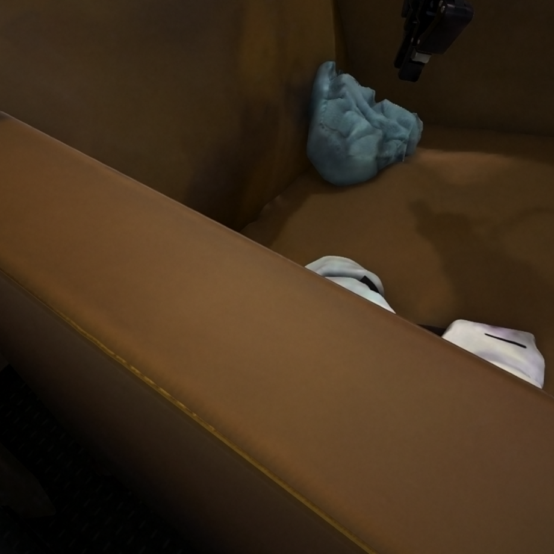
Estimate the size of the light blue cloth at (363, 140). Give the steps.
Physical span ≈ 13.1 cm
Edges: (309, 107), (395, 161)
Span in pixels = sqrt((395 - 309)^2 + (161 - 107)^2) = 102 px
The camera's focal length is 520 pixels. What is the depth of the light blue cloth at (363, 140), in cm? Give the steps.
Depth = focal length * physical span / span in pixels = 520 * 13.1 / 102 = 66.8 cm
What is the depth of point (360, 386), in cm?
21.1
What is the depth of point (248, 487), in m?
0.216
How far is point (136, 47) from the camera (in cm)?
47.5
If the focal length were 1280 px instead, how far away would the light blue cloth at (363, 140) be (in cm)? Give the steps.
Depth = focal length * physical span / span in pixels = 1280 * 13.1 / 102 = 164.4 cm
